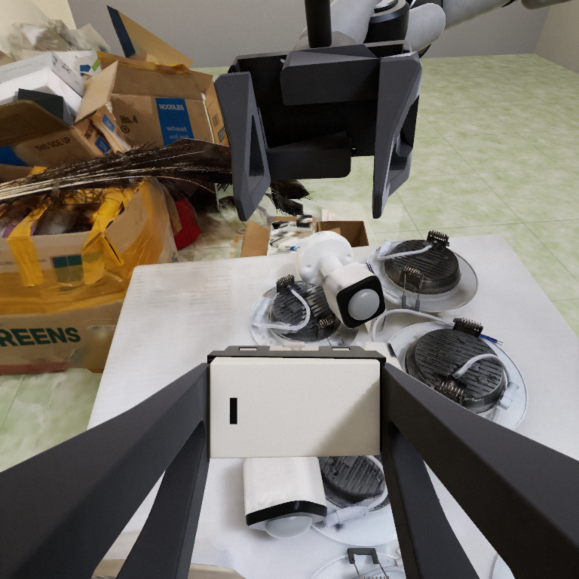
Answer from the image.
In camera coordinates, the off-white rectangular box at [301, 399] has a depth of 3.5 inches.
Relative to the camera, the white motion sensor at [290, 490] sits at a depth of 9.7 inches.
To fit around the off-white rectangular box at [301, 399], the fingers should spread 1.6 inches.
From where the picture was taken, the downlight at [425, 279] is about 15.4 inches away.
